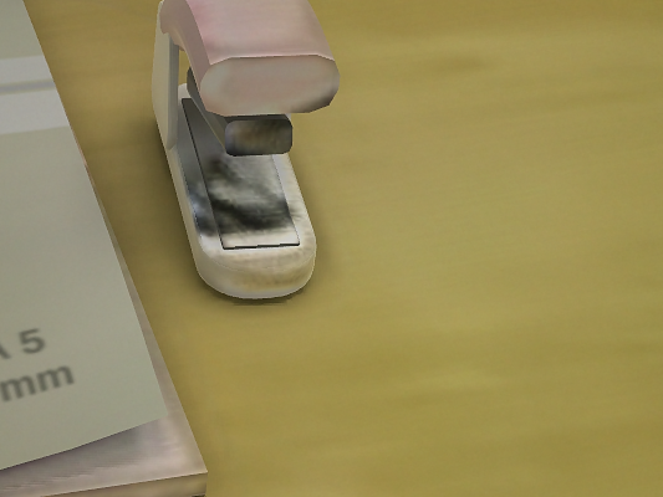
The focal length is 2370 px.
**Question:** How much distance separates the camera from the pink mini stapler seen at column 258, row 93? Use a full sentence.
**Answer:** The z-distance from the camera to the pink mini stapler seen at column 258, row 93 is 17.1 in.

**Question:** How much distance separates the camera from point column 445, row 247? Use a full sentence.
**Answer:** The z-distance from the camera to point column 445, row 247 is 18.4 in.

**Question:** How much distance separates the camera from point column 280, row 76? Use a full sentence.
**Answer:** The z-distance from the camera to point column 280, row 76 is 17.0 in.

**Question:** How much distance separates the camera from point column 518, row 0? Use a full sentence.
**Answer:** The z-distance from the camera to point column 518, row 0 is 21.3 in.

**Question:** How much distance separates the camera from point column 424, row 216? Use a full sentence.
**Answer:** The z-distance from the camera to point column 424, row 216 is 18.7 in.

**Question:** How much distance separates the camera from point column 505, row 324? Use a full sentence.
**Answer:** The z-distance from the camera to point column 505, row 324 is 17.8 in.

**Question:** Could you estimate how far point column 432, row 100 is from the camera? Use a full sentence.
**Answer:** In camera coordinates, point column 432, row 100 has a depth of 19.9 in.

**Question:** Say whether point column 291, row 57 is located less than 20 in from the camera that shot this.
**Answer:** yes

